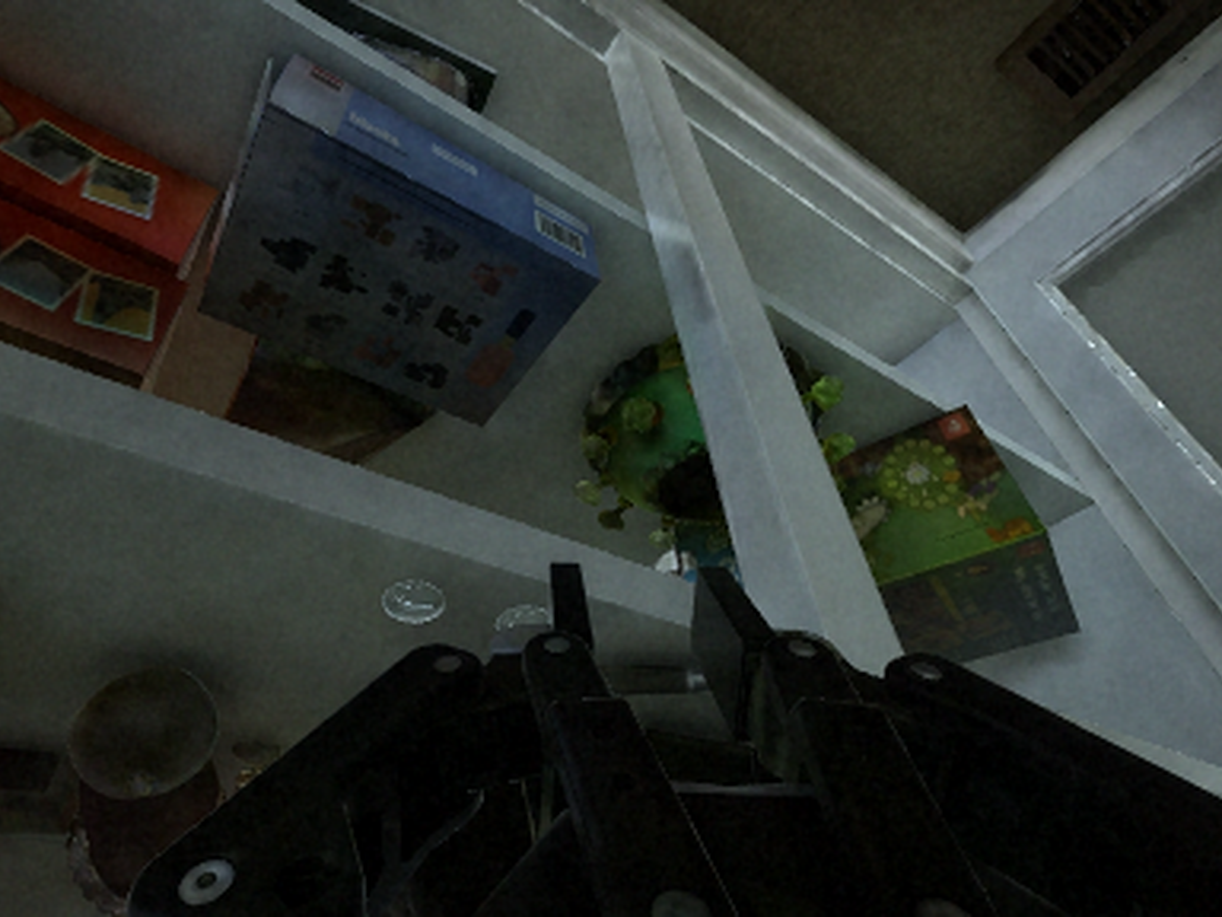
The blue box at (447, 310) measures 193 mm across.
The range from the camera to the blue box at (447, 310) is 412 mm.
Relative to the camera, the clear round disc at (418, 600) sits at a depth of 212 mm.
